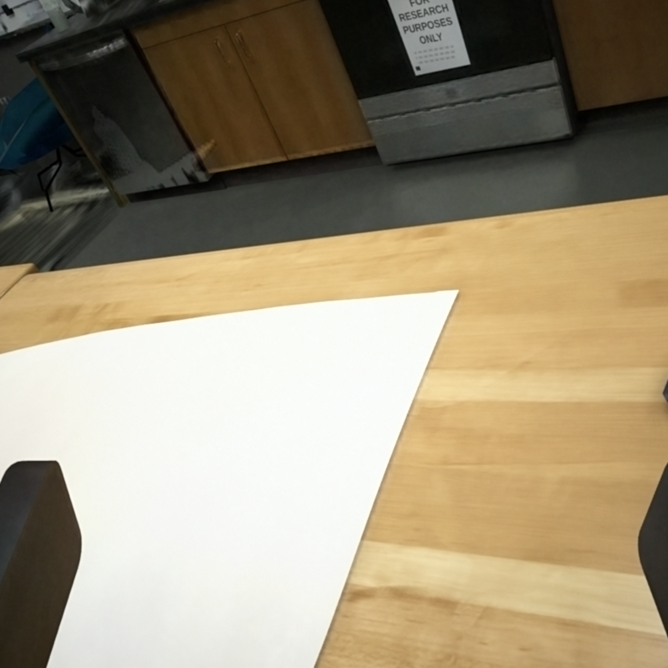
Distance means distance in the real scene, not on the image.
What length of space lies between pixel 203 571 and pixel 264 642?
7.0 centimetres

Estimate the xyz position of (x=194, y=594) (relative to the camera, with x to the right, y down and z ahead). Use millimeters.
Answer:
(-78, 146, 438)

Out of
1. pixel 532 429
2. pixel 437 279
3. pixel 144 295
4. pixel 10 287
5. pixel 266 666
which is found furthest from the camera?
pixel 10 287

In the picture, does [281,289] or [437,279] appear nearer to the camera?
[437,279]

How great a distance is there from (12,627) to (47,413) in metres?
0.607

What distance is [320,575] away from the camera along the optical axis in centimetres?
41.2

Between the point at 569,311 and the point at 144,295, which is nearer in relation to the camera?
the point at 569,311

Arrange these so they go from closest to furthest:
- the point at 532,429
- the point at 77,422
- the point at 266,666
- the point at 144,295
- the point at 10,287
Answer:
1. the point at 266,666
2. the point at 532,429
3. the point at 77,422
4. the point at 144,295
5. the point at 10,287

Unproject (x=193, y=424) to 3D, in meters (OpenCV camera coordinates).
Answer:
(-0.102, 0.066, 0.566)

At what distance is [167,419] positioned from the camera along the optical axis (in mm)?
585

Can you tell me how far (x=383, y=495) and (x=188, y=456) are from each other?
0.161m

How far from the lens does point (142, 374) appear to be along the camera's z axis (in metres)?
0.652

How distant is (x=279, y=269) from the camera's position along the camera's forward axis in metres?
0.703

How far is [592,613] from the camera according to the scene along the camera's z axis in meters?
0.340

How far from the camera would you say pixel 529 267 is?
21.79 inches

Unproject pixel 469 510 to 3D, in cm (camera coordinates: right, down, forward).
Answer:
(7.1, 9.3, 41.0)

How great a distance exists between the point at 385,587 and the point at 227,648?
0.287ft

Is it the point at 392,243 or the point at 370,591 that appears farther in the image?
the point at 392,243

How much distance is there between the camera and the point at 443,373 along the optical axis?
0.502 m

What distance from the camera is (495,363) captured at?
490 millimetres

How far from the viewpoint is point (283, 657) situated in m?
0.383

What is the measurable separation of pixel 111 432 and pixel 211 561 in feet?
0.621

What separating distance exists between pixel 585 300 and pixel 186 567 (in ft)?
0.977
